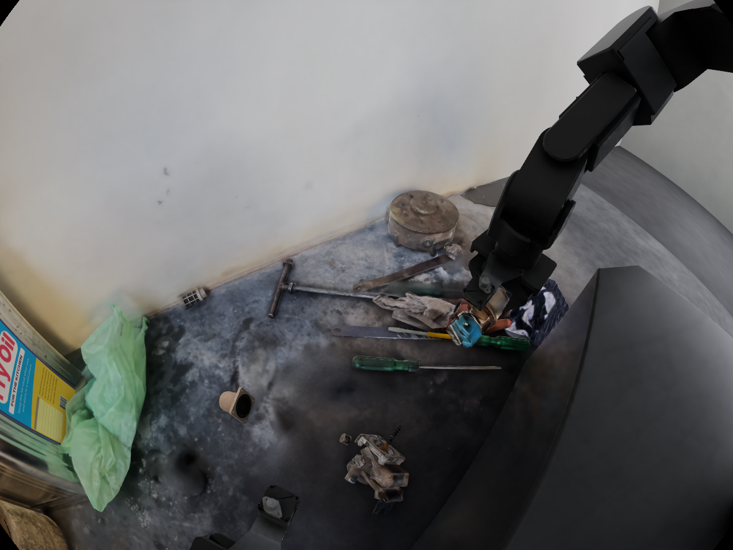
Of the two, the green plastic bag at x=93, y=451 and the round metal housing at x=431, y=230, which one is farther back?
[A] the round metal housing [B] the green plastic bag
A
narrower than 6.7 cm, the round metal housing at x=431, y=230?
[A] No [B] Yes
A
If you measured straight from the green plastic bag at x=93, y=451 to the round metal housing at x=431, y=230 with a ruler, what would you get?
[A] 70.4 cm [B] 49.1 cm
A
